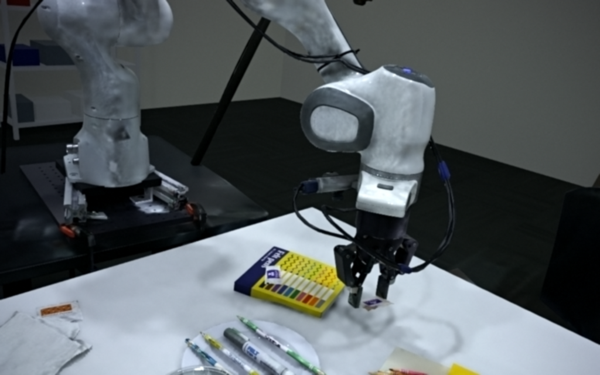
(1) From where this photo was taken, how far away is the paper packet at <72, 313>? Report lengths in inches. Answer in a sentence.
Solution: Measured from the camera, the paper packet at <72, 313> is 31.0in away.
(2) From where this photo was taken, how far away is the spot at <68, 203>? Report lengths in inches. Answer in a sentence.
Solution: Measured from the camera, the spot at <68, 203> is 39.5in away.
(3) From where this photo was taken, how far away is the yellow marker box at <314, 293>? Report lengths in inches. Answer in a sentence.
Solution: Measured from the camera, the yellow marker box at <314, 293> is 34.9in away.
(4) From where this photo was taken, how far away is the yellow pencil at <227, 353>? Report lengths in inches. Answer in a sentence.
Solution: Measured from the camera, the yellow pencil at <227, 353> is 28.2in away.
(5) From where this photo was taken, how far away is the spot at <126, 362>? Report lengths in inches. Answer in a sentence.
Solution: Measured from the camera, the spot at <126, 362> is 27.7in away.
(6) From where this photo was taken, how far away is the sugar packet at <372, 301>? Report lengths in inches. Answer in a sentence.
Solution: Measured from the camera, the sugar packet at <372, 301> is 31.4in away.
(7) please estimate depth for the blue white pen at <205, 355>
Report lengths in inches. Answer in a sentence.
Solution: The depth at the blue white pen at <205, 355> is 27.7in.
